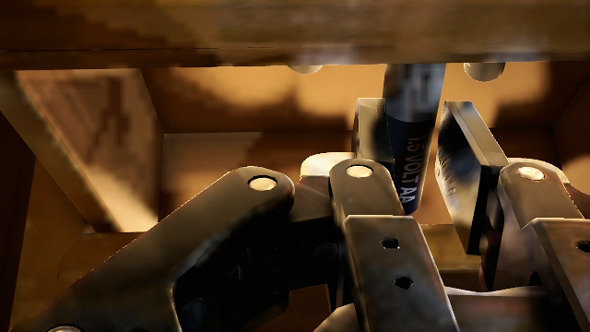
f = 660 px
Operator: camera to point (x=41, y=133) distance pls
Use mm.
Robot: 154 millimeters
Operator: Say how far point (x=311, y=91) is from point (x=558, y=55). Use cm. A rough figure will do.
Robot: 15 centimeters
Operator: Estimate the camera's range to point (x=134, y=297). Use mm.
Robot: 91 millimeters
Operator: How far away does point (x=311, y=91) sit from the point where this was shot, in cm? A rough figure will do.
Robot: 26 centimeters
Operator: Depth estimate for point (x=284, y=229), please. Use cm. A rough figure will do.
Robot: 12 centimeters
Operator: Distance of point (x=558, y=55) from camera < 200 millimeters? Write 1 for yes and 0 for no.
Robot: 1
